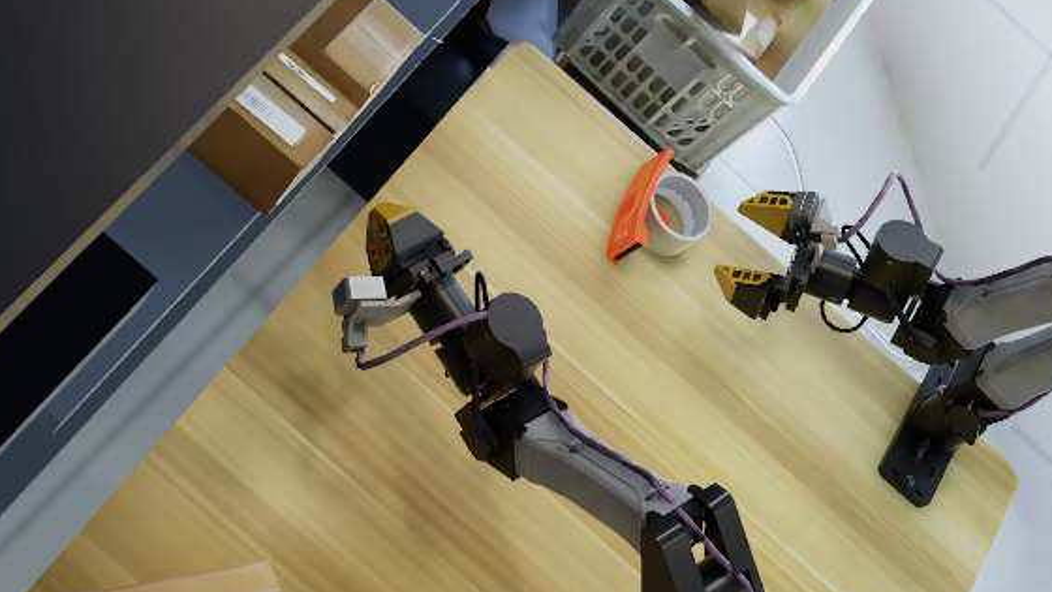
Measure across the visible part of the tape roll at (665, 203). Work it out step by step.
Real span ≈ 12.7 cm
Opposite edges: (608, 238), (699, 184)
Span in pixels = √((699 − 608)² + (238 − 184)²) = 106 px
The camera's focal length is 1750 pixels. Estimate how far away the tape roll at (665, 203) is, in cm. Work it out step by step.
Depth = focal length × real span ÷ span in pixels = 1750 × 12.7 ÷ 106 = 209.7 cm
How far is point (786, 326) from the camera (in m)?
2.043
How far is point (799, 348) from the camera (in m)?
2.036
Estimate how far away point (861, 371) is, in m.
2.057
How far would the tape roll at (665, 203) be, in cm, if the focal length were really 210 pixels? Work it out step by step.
Depth = focal length × real span ÷ span in pixels = 210 × 12.7 ÷ 106 = 25.2 cm
